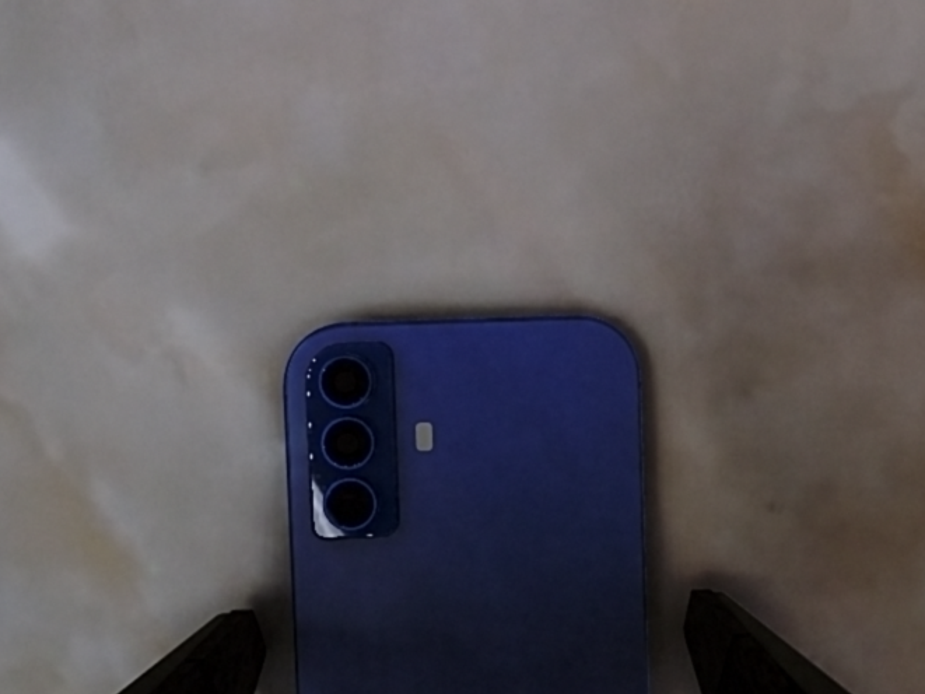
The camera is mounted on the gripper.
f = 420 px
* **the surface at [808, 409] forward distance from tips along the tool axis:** 2.0 cm.
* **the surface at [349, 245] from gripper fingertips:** 8.5 cm.
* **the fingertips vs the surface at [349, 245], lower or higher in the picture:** Lower.
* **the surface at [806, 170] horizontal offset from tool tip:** 7.4 cm right.
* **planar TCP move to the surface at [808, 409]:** 7.5 cm right / 3.9 cm up.
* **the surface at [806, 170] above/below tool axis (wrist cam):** 8.9 cm up.
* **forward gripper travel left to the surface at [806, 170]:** 3.9 cm.
